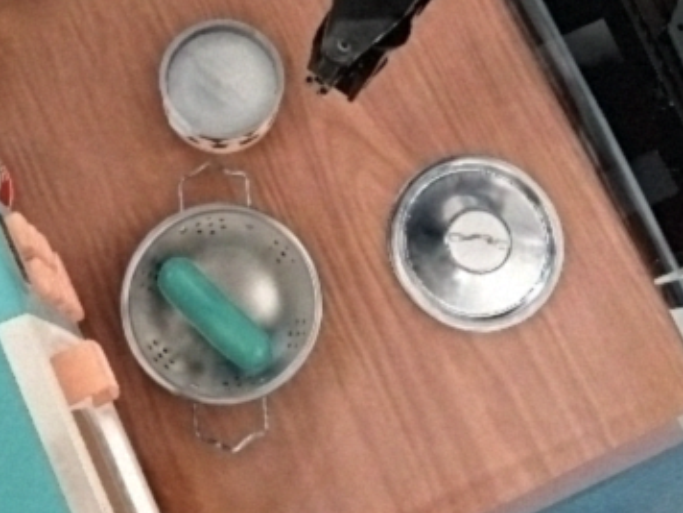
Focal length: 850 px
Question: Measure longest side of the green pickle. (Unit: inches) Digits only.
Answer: 2.8

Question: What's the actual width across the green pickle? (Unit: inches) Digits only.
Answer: 0.9

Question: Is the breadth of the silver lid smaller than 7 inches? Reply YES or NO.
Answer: YES

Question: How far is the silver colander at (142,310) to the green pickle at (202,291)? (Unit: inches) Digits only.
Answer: 1.3

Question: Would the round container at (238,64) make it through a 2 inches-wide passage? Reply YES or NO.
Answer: NO

